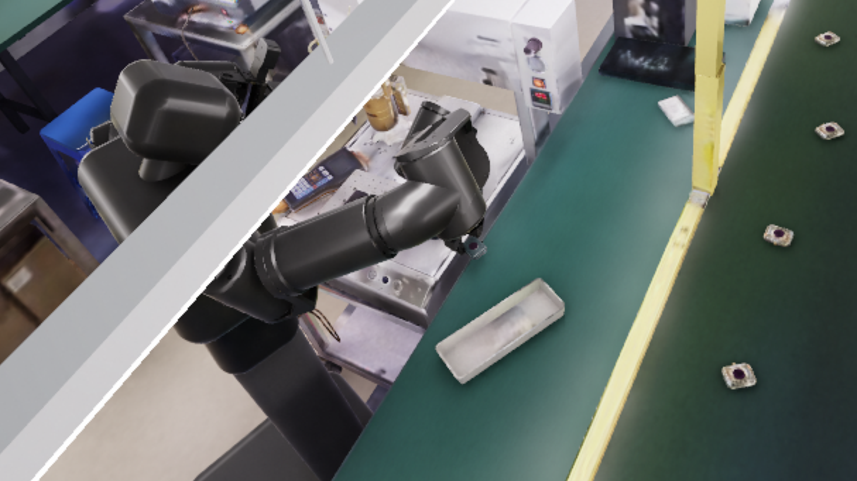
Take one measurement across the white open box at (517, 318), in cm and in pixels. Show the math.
True span ≈ 23.3 cm
Edges: (447, 365), (556, 293)
Span in the image = sqrt((556 - 447)^2 + (365 - 293)^2) = 131 px
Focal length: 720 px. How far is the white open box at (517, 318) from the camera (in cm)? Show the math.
Distance = focal length * true span / span in the image = 720 * 23.3 / 131 = 128.1 cm
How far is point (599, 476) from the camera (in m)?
1.089
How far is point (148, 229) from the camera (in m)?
0.559
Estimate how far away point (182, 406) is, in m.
2.188
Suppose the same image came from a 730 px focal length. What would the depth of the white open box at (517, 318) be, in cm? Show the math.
Distance = focal length * true span / span in the image = 730 * 23.3 / 131 = 129.8 cm
